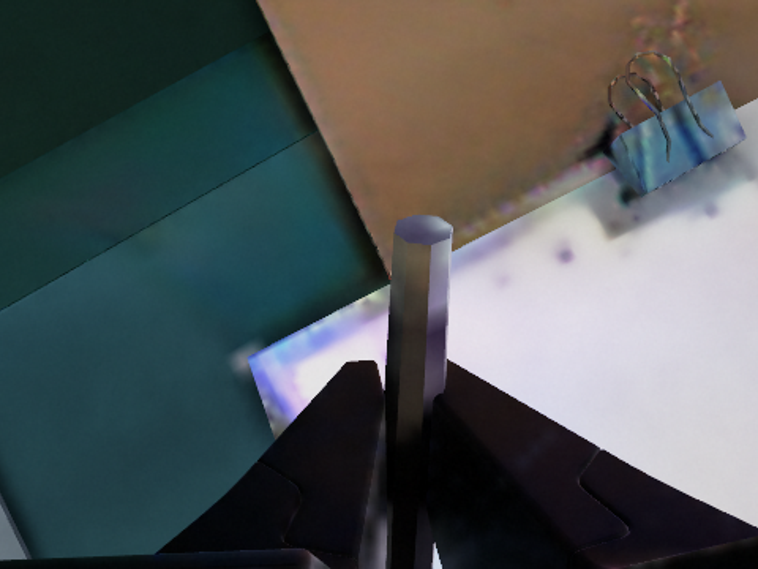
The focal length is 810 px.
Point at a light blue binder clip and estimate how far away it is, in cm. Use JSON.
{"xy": [651, 146], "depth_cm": 25.0}
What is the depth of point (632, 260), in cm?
25.2
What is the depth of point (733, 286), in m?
0.251
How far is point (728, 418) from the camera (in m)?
0.243
